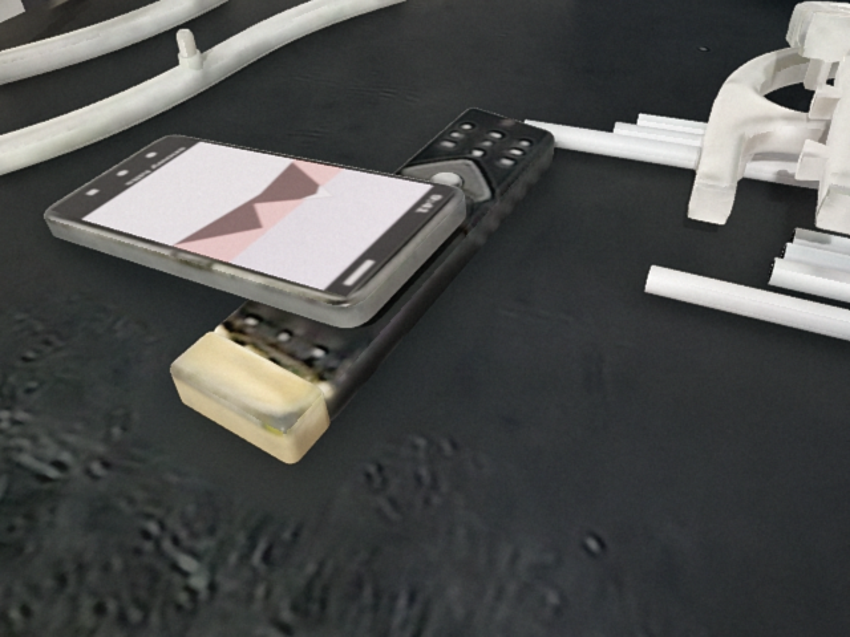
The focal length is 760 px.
**Would the small beige block go between two walls 0.48 inches apart?
1) Yes
2) No**
2)

**Measure the small beige block for me, longest side.
1) 4 inches
2) 1 inch
3) 2 inches**
3)

